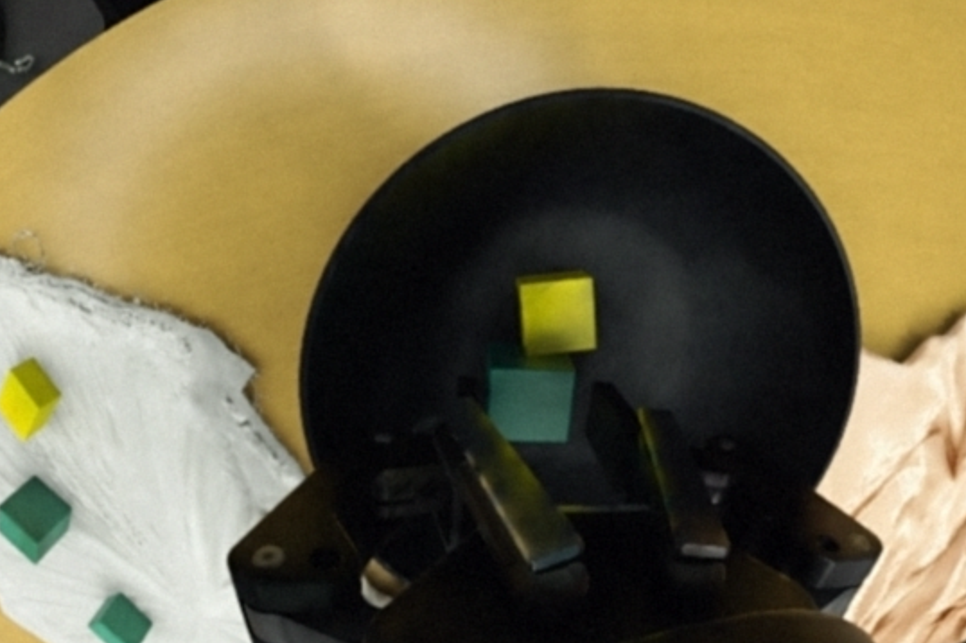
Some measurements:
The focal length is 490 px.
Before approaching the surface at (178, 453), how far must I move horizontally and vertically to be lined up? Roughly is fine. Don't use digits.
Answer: Left by seventeen centimetres, then down by five centimetres.
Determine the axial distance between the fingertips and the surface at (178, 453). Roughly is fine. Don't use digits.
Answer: Three centimetres.
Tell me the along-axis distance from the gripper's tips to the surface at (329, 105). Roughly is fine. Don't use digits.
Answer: Three centimetres.
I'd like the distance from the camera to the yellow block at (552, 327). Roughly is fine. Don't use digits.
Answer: Seventeen centimetres.
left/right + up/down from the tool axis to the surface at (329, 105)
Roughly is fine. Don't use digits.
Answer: Left by eight centimetres, then up by eleven centimetres.
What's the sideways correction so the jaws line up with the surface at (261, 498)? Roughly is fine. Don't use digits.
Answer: Left by twelve centimetres.
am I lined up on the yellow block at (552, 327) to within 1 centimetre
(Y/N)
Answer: N.
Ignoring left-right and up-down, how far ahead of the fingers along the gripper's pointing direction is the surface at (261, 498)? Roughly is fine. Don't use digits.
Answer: Three centimetres.
